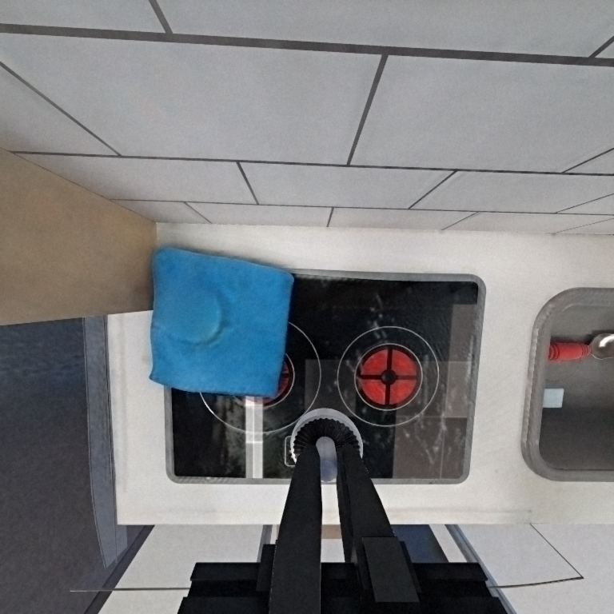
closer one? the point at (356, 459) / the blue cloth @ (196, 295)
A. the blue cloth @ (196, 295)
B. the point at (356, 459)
B
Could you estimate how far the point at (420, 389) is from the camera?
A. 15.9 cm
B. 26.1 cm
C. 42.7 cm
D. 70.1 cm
A
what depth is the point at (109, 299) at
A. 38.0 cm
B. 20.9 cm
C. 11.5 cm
C
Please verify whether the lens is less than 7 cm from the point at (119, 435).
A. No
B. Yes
A
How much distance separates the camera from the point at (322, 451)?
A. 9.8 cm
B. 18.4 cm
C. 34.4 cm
A
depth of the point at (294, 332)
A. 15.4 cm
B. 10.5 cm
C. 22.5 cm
A
